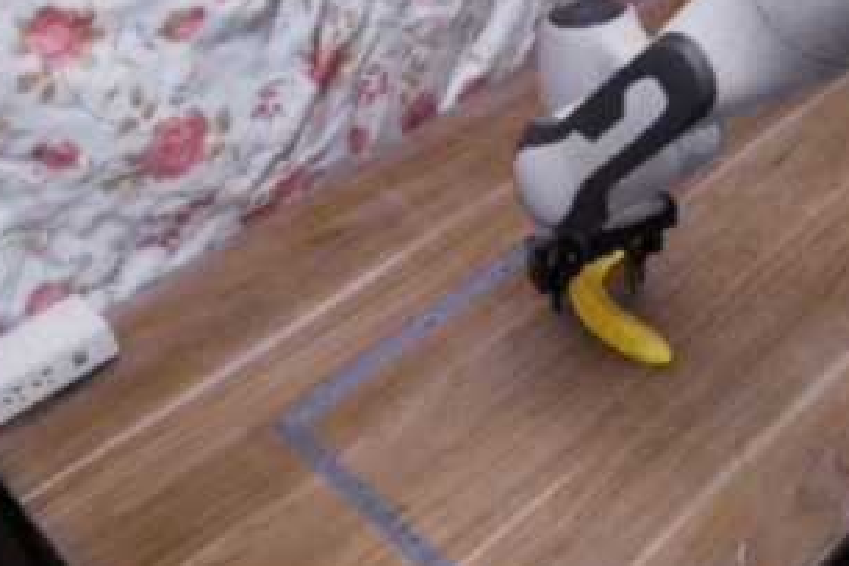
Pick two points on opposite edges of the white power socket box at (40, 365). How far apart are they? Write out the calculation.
Actual size ~ 8.2 cm
Edge pixels: (16, 326), (57, 393)
Size in pixels = sqrt((57 - 16)**2 + (393 - 326)**2) = 79 px
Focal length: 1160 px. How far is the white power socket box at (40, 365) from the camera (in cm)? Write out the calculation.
Distance from the camera = focal length * actual size / size in pixels = 1160 * 8.2 / 79 = 120.4 cm
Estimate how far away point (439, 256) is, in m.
1.30
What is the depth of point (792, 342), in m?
1.17
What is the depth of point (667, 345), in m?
1.15
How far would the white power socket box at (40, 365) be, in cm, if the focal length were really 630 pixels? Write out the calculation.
Distance from the camera = focal length * actual size / size in pixels = 630 * 8.2 / 79 = 65.4 cm
